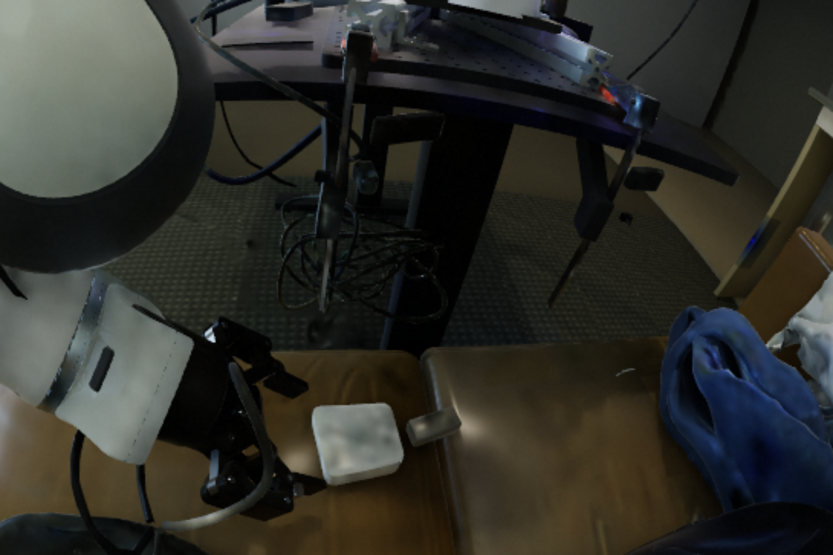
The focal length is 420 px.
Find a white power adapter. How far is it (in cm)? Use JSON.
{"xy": [369, 427], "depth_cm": 38.0}
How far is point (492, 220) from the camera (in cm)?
146.6
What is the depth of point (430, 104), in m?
0.288
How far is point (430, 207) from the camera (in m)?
0.449
